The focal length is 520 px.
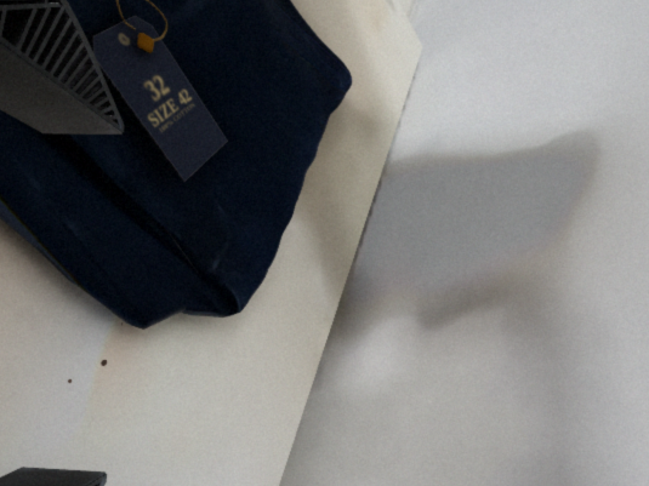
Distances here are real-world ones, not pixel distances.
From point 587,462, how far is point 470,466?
0.07 metres

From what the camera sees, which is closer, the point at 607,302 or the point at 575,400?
the point at 575,400

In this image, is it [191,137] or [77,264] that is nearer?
[77,264]

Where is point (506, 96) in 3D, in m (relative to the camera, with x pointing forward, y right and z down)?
(0.558, 0.195, -0.156)

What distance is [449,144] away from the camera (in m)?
0.56

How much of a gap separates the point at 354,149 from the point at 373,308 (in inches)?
6.48

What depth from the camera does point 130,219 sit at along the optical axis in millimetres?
289

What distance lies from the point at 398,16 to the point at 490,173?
281 mm

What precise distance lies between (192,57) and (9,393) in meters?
0.22

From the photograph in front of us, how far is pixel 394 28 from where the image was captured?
2.119 ft

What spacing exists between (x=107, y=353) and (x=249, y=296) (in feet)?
0.30

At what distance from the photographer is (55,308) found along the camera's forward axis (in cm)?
27.5

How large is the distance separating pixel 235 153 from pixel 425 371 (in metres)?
0.21

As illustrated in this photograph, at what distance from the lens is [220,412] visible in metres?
0.34

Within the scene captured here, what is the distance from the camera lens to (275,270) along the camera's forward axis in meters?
0.41

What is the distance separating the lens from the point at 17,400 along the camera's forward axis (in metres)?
0.25

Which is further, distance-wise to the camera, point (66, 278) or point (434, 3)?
point (434, 3)

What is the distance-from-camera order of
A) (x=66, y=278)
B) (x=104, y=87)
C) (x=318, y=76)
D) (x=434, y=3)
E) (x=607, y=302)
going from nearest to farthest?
(x=104, y=87), (x=66, y=278), (x=607, y=302), (x=318, y=76), (x=434, y=3)

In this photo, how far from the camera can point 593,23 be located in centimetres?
55.2

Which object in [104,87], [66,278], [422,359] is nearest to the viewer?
[104,87]

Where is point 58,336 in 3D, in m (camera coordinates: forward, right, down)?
(0.274, -0.136, 0.048)

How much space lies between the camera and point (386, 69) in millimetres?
611

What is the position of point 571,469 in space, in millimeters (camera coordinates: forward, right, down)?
(291, 142, 130)
